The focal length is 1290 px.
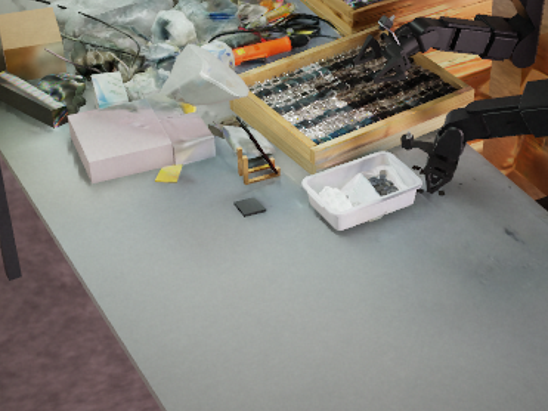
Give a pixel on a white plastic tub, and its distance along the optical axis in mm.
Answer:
[409, 178], 2932 mm

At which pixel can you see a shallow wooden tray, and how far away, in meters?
(310, 150), 2.993 meters

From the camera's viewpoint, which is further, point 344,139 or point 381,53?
point 381,53

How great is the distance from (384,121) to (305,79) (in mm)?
307

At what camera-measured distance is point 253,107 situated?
3.172 m

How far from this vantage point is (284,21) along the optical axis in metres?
3.622

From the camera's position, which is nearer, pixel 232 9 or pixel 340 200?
pixel 340 200

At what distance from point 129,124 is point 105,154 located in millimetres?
133

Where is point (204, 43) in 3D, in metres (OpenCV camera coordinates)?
(-0.189, -0.439, 3.514)

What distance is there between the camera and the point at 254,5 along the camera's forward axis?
142.25 inches

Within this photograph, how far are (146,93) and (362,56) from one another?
1.854 ft

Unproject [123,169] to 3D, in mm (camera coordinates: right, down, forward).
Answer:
(-355, -85, 3054)

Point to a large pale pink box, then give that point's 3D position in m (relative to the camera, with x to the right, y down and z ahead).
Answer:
(133,150), at (-0.330, -0.130, 3.045)

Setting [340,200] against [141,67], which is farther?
[141,67]

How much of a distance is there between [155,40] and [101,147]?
52.5 centimetres

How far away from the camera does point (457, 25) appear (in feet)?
10.477

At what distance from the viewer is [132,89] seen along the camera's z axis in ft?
10.879

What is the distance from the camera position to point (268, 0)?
364.9 centimetres

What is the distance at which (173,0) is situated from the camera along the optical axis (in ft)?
11.927

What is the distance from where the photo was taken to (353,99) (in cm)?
319.1
